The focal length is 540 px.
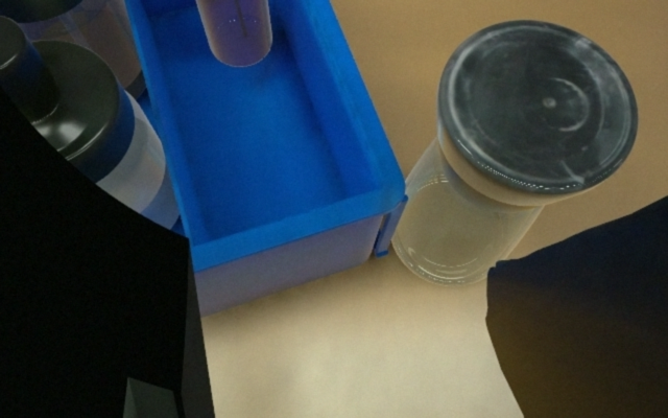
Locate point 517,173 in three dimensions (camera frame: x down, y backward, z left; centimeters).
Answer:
(-1.1, -16.2, -5.5)

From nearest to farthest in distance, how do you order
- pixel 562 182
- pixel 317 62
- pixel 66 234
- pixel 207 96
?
pixel 66 234
pixel 562 182
pixel 317 62
pixel 207 96

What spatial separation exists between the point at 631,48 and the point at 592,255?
0.327 meters

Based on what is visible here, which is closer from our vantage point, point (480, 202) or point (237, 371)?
point (480, 202)

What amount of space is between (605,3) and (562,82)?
0.743ft

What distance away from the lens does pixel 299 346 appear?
0.272 metres

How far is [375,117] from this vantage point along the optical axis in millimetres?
222

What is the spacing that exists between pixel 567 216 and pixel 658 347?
0.259 meters

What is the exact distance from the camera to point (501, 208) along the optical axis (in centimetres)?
19.2

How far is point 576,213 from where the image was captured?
30.0cm

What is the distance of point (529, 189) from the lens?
0.162m

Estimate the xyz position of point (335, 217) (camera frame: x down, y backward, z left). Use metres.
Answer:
(0.003, -0.206, -0.001)

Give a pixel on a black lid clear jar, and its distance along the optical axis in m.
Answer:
(518,82), 0.174 m

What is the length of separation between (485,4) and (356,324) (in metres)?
0.223

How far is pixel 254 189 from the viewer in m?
0.293

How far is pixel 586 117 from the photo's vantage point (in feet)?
0.557

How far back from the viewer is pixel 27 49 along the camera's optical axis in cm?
16.7

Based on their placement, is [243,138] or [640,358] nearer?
[640,358]
